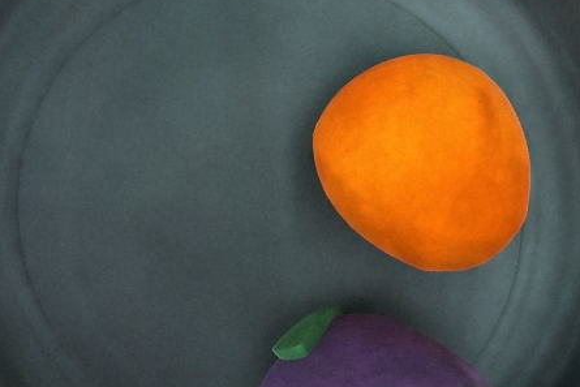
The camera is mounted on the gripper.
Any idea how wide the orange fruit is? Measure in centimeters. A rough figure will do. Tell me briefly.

The orange fruit: about 5 centimetres.

